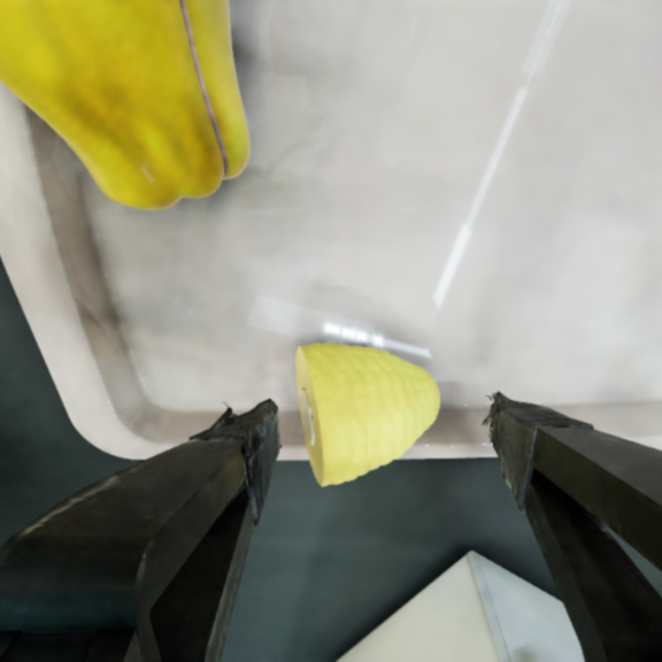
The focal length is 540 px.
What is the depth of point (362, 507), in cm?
18.8
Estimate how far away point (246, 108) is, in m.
0.128
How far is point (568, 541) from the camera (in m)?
0.110
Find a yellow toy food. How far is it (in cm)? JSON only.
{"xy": [355, 394], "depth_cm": 12.9}
